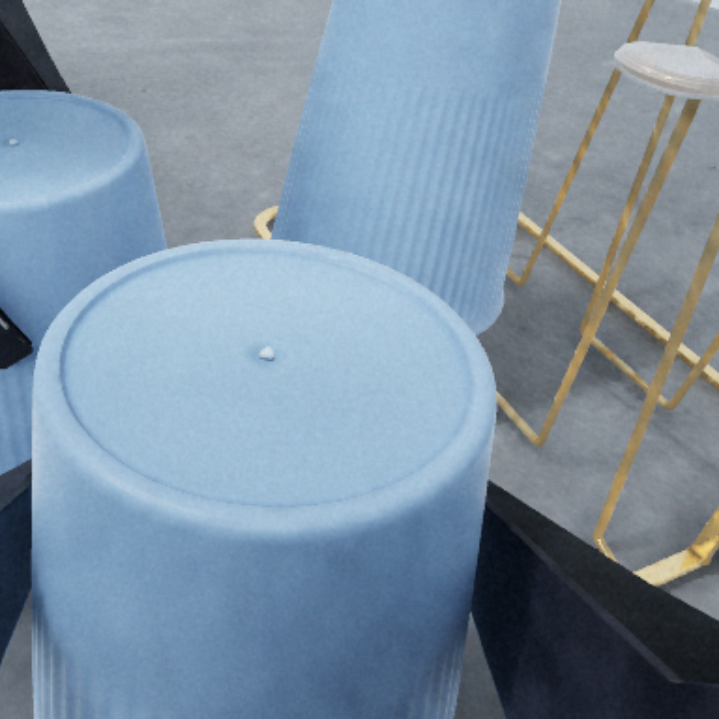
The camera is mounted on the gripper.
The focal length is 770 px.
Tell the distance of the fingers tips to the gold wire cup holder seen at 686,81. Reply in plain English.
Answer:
The gold wire cup holder seen at 686,81 sits 10.6 cm from the gripper's fingertips.
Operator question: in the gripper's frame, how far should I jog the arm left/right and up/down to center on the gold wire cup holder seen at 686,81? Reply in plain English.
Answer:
In the gripper's own frame, pointing the fingers straight at the gold wire cup holder seen at 686,81 calls for a shift of 7.7 cm right and 6.4 cm up.
